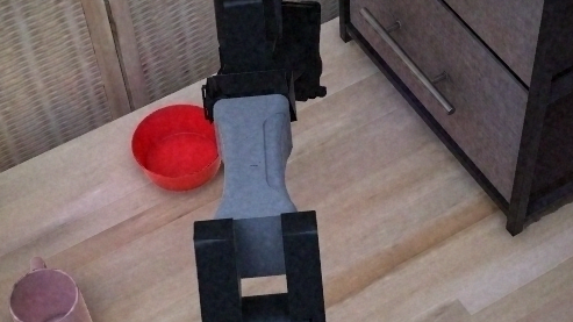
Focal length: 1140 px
1. Depth ordering question: the red bowl at (174, 154) in front of the pink cup at (59, 321) relative to the camera? Yes or no?
no
2. Need depth of the point at (560, 65) from the camera.
I'd say 3.8 feet.
3. Report the depth value at the point at (437, 116).
It's roughly 4.7 feet from the lens.
4. Next, the distance between the pink cup at (59, 321) and the red bowl at (174, 154).
Around 1.1 feet, point to point.
5. please estimate depth for the point at (273, 255)
That's 2.8 feet.
6. Looking at this photo, what's the depth of the point at (552, 198)?
I'd say 4.5 feet.
